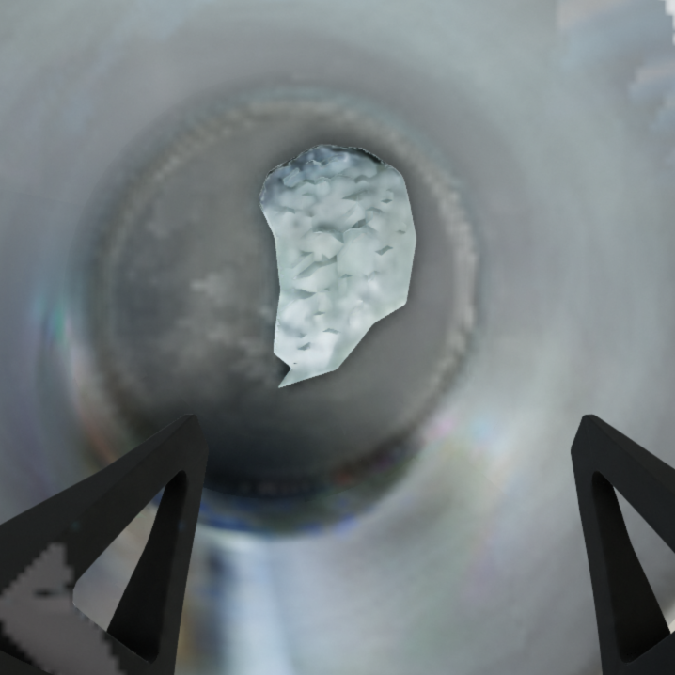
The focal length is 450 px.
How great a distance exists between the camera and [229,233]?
0.273 metres

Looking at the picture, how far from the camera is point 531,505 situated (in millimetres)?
221

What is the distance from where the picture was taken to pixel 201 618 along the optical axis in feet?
0.610

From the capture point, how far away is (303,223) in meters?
0.255

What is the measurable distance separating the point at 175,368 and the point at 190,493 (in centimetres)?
19.3

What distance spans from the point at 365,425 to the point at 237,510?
113 mm

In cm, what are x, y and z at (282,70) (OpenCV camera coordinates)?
(-3.5, -15.4, 22.8)

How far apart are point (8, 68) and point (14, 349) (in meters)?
0.127

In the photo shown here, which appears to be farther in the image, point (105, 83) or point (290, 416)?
point (290, 416)

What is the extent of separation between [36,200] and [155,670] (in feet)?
0.590

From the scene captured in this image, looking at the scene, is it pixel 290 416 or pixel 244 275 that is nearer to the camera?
pixel 244 275

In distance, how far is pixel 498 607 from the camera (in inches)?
7.27

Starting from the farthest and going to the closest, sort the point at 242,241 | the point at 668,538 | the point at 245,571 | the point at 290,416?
the point at 290,416, the point at 242,241, the point at 245,571, the point at 668,538

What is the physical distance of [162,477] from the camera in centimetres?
9.2

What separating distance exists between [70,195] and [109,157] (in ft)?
0.107

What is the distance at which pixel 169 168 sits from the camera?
9.95 inches

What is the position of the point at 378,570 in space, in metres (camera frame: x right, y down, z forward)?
(0.022, 0.138, 0.241)

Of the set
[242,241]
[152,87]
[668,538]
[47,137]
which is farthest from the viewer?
[242,241]

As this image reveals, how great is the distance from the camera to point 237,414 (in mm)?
302

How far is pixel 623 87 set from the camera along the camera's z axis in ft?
0.422

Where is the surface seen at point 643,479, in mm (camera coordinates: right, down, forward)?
(59, 28, 70)

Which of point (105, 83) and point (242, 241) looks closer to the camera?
point (105, 83)

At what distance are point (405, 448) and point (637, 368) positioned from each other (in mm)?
185
